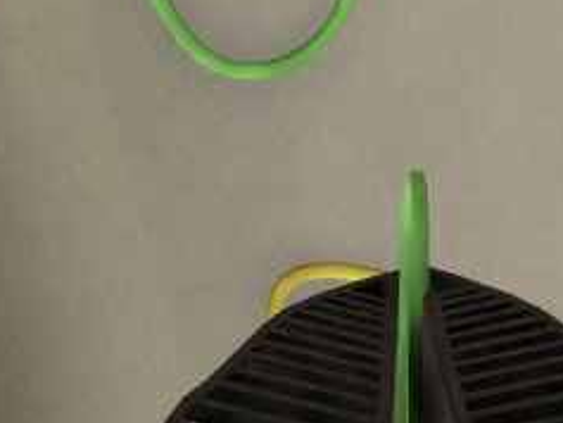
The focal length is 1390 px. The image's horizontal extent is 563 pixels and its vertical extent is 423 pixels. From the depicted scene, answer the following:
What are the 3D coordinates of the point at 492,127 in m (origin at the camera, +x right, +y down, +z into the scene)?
(0.040, -0.016, 0.260)

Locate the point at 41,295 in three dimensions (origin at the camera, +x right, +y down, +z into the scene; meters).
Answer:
(-0.041, 0.014, 0.238)

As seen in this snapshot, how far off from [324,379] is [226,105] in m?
0.099

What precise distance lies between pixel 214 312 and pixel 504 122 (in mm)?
65

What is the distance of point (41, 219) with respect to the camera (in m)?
0.235

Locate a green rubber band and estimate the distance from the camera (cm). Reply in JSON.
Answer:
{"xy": [340, 15], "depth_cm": 24.2}

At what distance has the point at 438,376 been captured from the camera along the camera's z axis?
152 millimetres

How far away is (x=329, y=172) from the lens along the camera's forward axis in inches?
9.86

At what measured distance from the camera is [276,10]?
0.240 meters

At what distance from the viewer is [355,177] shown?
0.828 ft

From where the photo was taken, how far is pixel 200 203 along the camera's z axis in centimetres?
24.4

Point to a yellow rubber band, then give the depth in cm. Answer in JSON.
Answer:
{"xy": [279, 298], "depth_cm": 25.0}

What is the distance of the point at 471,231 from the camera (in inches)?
10.37

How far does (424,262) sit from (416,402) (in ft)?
0.056

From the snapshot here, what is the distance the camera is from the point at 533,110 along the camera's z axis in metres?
0.262

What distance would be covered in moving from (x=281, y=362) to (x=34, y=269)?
9.3 centimetres
